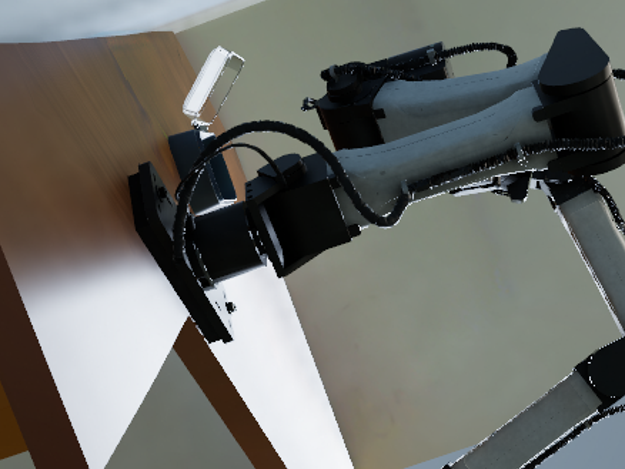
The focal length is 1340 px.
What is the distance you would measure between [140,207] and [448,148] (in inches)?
10.58

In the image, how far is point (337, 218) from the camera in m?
1.18

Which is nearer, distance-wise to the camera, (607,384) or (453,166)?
(453,166)

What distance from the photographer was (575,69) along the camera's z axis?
1.15 m

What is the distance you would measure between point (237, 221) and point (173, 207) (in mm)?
60

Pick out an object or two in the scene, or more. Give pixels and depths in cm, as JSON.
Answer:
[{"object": "dark blue soap box", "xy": [216, 73], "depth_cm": 139.2}]

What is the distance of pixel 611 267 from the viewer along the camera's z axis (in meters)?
1.65

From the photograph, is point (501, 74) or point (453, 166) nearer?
point (453, 166)

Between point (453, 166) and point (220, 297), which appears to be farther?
point (220, 297)

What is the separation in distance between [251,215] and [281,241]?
0.168 ft

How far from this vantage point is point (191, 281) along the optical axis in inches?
46.14

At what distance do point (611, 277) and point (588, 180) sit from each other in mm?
123

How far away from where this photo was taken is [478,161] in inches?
45.70

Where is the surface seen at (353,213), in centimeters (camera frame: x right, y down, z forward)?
(3.6, -1.9, 118.1)

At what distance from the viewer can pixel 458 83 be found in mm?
1270

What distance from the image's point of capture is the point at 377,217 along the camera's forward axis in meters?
1.13

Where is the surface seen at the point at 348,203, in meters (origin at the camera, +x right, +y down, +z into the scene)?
(0.032, -0.028, 1.177)

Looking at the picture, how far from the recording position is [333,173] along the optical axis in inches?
46.02
